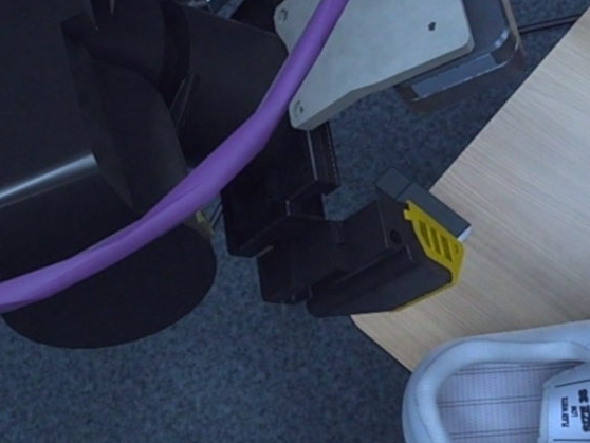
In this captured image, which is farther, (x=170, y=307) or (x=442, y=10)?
(x=442, y=10)

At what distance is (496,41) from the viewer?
0.240m

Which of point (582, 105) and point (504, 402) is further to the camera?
point (582, 105)

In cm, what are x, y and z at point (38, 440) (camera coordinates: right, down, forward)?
(-38.5, 32.9, 114.7)

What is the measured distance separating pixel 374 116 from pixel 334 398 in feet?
1.430

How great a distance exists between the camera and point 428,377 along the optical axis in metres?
0.388

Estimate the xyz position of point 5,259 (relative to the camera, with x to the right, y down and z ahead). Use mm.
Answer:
(-67, 9, 179)

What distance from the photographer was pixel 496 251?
51.1 cm

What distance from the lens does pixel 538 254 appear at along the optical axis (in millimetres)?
506

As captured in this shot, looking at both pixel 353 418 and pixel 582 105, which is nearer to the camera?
pixel 582 105

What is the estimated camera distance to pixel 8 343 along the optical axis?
1206mm

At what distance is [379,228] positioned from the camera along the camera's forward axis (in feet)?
0.908

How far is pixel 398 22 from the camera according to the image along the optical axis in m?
0.250

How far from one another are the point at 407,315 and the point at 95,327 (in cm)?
32.5

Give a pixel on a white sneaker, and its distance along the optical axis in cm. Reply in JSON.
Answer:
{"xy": [513, 426], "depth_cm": 45.0}

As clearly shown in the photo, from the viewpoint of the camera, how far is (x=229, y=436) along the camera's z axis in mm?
1098

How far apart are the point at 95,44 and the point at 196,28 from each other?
0.129 feet

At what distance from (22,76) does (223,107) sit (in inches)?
3.50
